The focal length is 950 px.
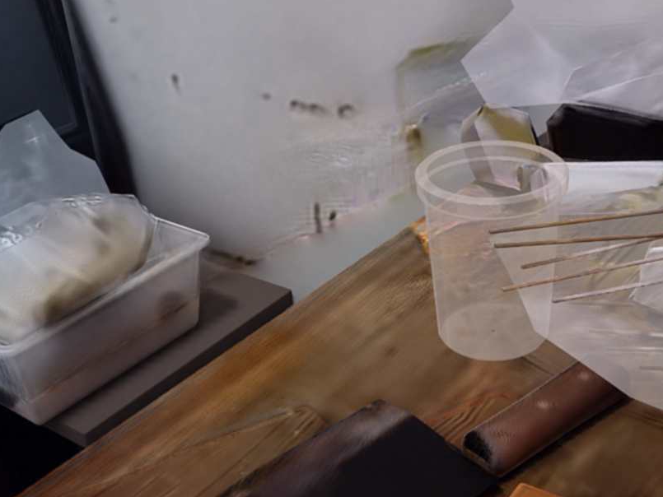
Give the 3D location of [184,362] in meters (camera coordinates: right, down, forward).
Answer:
(-0.187, 0.145, 1.218)

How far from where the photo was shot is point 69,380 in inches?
44.52

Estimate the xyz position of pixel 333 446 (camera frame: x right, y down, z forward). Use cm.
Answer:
(0.1, 11.7, 56.4)

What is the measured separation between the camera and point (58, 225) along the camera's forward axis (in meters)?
1.170

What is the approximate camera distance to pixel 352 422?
583mm

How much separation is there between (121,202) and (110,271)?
146mm

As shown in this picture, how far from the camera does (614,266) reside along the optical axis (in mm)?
563

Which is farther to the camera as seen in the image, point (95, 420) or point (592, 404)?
point (95, 420)

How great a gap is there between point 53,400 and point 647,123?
28.95 inches

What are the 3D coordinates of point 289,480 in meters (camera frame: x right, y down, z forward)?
(-0.024, 0.131, 0.542)

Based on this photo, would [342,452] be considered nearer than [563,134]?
Yes

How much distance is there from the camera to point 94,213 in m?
1.213

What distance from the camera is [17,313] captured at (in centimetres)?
107.4

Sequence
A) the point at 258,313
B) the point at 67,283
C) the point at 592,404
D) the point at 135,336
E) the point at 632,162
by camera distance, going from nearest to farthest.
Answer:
1. the point at 592,404
2. the point at 632,162
3. the point at 67,283
4. the point at 135,336
5. the point at 258,313

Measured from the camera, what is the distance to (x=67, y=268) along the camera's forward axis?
110.9 cm

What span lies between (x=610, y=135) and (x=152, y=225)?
0.679 m

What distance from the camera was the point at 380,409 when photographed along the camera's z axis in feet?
1.941

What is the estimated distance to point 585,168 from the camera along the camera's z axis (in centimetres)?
74.1

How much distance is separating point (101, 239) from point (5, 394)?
0.698 feet

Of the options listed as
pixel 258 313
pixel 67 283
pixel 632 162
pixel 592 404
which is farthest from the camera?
pixel 258 313

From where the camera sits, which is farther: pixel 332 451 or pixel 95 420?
pixel 95 420

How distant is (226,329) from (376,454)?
74.6 centimetres

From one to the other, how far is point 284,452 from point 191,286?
70.1 cm
